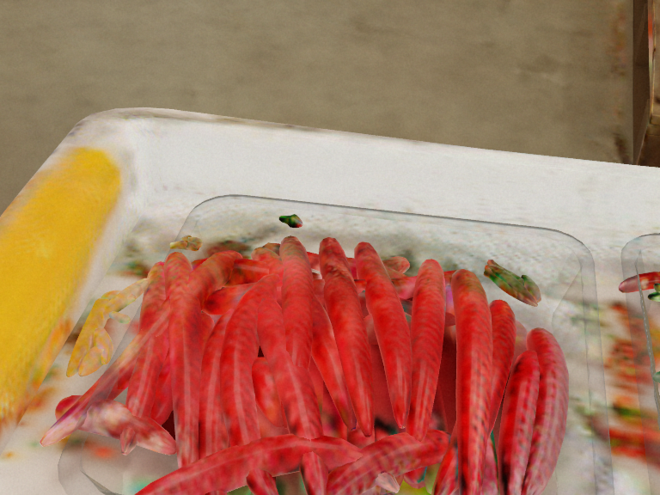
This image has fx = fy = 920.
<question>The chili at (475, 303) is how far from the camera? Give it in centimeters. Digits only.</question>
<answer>25.0</answer>
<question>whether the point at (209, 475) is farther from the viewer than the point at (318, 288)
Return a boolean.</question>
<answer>False</answer>
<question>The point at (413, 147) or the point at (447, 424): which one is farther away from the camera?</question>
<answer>point at (413, 147)</answer>
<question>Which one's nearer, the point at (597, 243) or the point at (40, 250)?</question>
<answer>point at (40, 250)</answer>
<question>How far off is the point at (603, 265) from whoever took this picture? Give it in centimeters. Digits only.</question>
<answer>30.8</answer>
